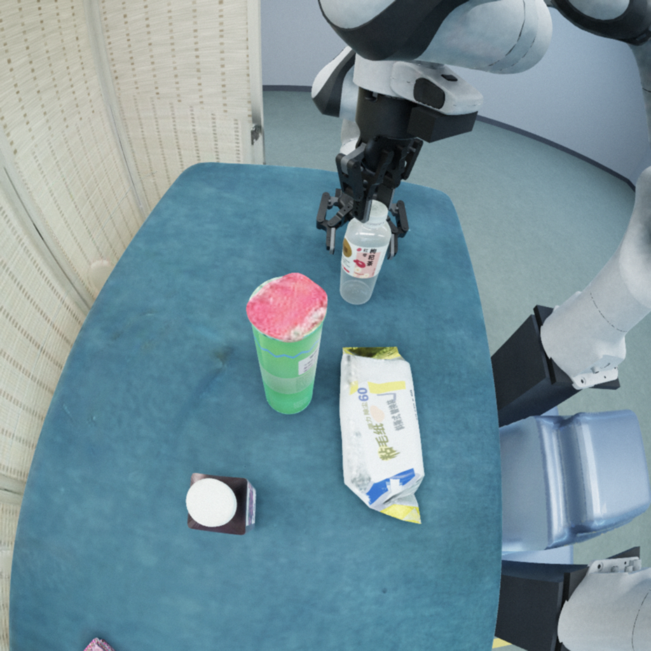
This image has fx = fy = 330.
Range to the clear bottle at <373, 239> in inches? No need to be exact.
16 inches.
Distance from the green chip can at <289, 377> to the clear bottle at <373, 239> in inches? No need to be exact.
It's about 8 inches.
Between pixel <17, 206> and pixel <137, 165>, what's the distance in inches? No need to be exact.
Straight line: 22 inches.
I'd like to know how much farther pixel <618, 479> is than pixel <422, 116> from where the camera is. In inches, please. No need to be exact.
Roughly 5 inches.
